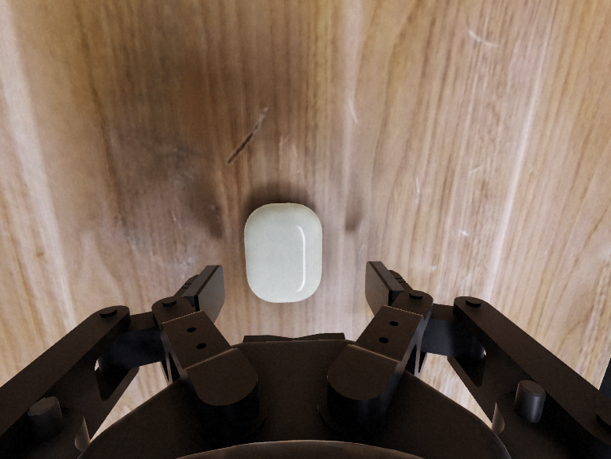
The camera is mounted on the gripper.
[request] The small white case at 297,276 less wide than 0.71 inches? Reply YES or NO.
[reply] NO
